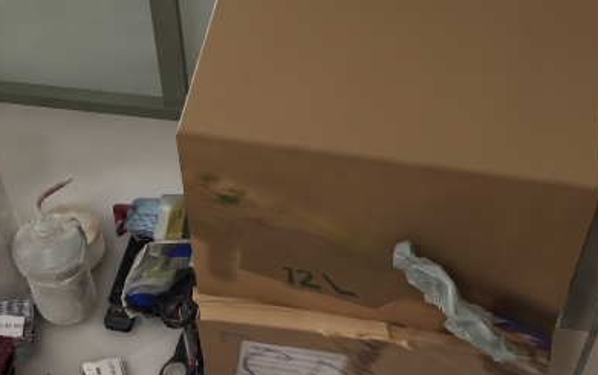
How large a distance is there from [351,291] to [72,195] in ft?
1.78

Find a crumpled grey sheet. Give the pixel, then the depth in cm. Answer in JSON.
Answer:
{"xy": [444, 291], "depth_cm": 86.8}

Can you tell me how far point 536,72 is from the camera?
88.3 cm

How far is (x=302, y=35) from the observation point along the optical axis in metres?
0.91

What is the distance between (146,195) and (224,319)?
0.43 m

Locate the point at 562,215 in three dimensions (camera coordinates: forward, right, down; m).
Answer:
(0.850, 0.184, 0.020)

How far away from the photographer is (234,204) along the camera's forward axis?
0.91 m

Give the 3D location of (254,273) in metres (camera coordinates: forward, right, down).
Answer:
(0.986, -0.037, 0.071)

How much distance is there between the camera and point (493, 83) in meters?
0.88

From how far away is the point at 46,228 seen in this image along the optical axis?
1195 mm

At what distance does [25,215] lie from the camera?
1.40 metres

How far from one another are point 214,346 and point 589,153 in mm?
388

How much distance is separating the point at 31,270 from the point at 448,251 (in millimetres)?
493

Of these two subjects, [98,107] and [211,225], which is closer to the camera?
[211,225]

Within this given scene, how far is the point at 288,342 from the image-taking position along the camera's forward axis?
3.379ft

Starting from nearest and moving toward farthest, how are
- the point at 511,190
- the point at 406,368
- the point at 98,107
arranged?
the point at 511,190, the point at 406,368, the point at 98,107

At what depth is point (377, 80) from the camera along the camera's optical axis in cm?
88.0
